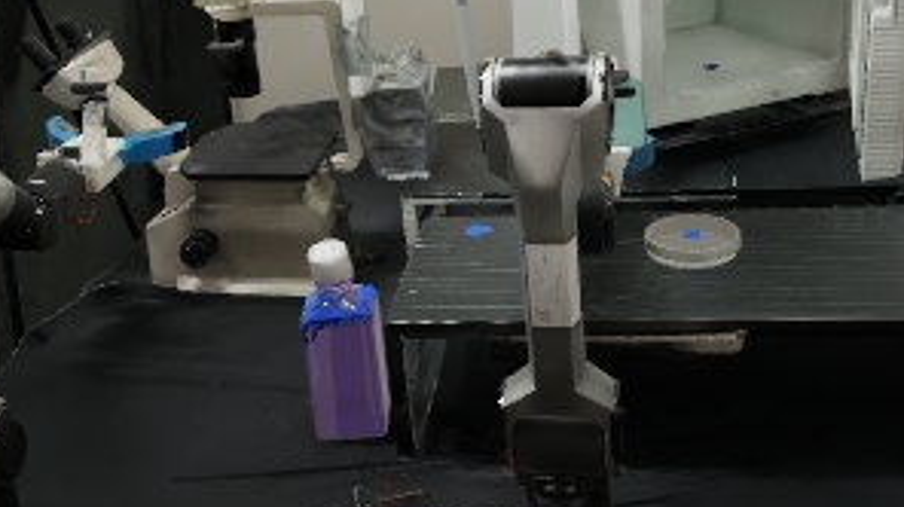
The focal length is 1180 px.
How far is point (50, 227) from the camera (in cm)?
122.3
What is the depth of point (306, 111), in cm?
230.6
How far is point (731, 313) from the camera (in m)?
1.067
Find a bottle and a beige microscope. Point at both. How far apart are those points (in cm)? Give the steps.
Bottle: at (352, 355), depth ≈ 117.9 cm
Beige microscope: at (264, 172), depth ≈ 146.3 cm
Difference across the image ≈ 21.5 cm
Depth difference = 146.3 − 117.9 = 28.4 cm
Distance = √(difference across the image² + depth difference²) = √(21.5² + 28.4²) = 35.6 cm
